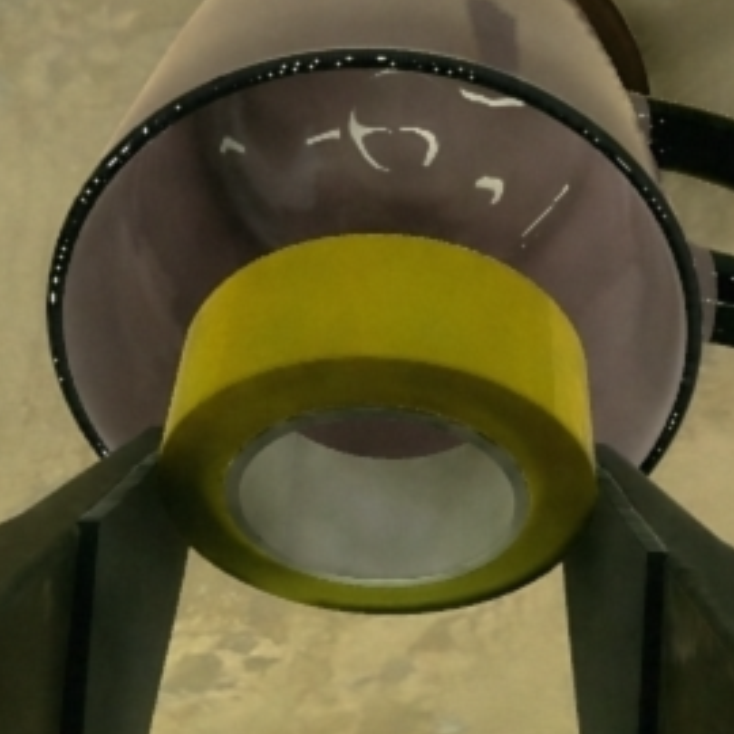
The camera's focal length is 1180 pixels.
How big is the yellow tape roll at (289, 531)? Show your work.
True span ≈ 4.3 cm
Opposite edges: (165, 424), (592, 424)
Apparent span = 592 - 165 = 427 px
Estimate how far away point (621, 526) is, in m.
0.113
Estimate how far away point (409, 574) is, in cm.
13.7
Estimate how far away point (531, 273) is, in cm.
23.6
